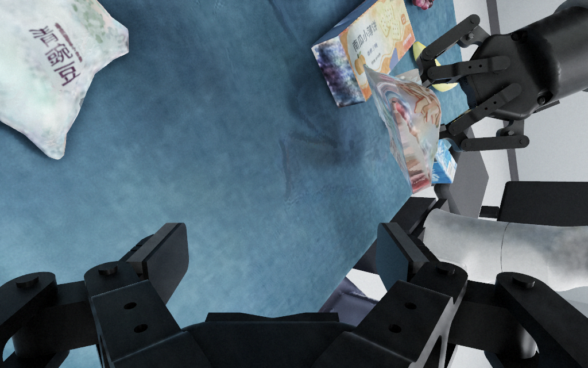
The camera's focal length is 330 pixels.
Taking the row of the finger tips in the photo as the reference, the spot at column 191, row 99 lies above it.
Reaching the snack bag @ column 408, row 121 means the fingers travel 89 mm to the right, 45 mm up and 110 mm forward.
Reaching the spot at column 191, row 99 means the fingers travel 99 mm to the left, 60 mm up and 210 mm forward.
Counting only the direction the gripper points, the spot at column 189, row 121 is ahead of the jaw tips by 204 mm.
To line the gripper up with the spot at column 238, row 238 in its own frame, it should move 58 mm to the left and 94 mm down.
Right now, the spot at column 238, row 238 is 243 mm from the gripper tips.
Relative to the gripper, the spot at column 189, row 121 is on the left.
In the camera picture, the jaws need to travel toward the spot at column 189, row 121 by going up.
